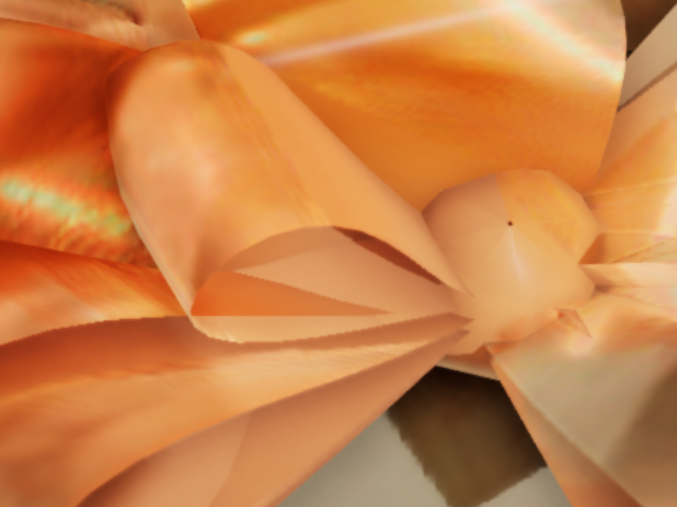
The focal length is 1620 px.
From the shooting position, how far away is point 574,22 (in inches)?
6.50

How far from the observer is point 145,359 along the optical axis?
15.0cm

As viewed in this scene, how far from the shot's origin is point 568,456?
0.174 meters

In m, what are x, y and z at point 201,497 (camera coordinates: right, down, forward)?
(-0.013, 0.024, 0.159)

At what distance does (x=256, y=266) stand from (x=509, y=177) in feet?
0.108

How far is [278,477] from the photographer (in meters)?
0.162

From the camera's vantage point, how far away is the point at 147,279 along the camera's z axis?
150 millimetres

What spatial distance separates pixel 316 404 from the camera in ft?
0.552

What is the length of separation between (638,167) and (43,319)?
76 mm

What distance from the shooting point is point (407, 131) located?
0.555 feet

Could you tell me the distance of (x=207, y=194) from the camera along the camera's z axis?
0.466ft

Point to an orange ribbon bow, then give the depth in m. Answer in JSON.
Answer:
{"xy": [36, 424], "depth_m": 0.139}

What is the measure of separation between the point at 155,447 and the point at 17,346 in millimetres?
17

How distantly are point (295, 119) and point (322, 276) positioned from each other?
0.021 m

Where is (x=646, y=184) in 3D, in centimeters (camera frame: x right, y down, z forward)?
(3.4, -0.8, 18.3)
